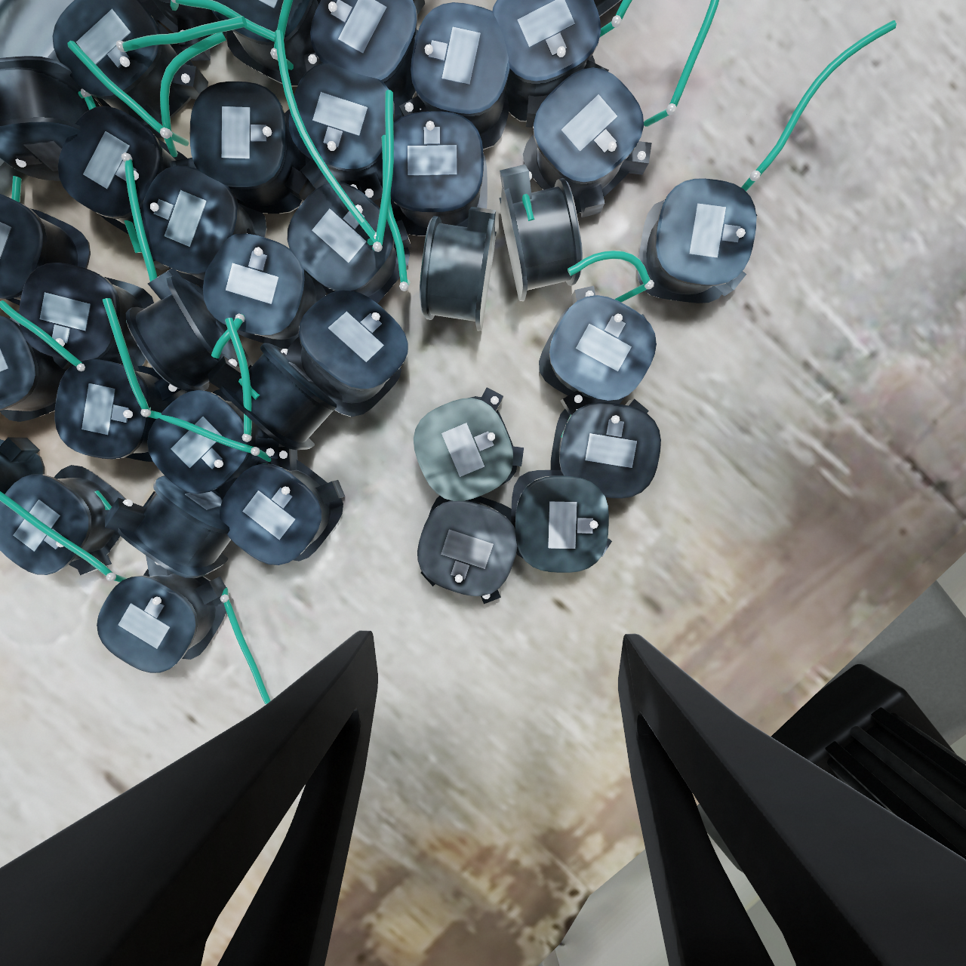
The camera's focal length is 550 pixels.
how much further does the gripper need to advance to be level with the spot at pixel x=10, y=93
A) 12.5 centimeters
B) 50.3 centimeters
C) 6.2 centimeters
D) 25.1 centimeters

A)

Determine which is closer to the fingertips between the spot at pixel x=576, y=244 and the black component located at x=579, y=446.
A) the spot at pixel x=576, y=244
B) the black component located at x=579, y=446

B)

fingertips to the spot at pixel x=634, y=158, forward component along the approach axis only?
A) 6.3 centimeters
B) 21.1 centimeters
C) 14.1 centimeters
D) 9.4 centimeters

C)

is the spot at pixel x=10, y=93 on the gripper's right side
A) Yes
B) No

B)

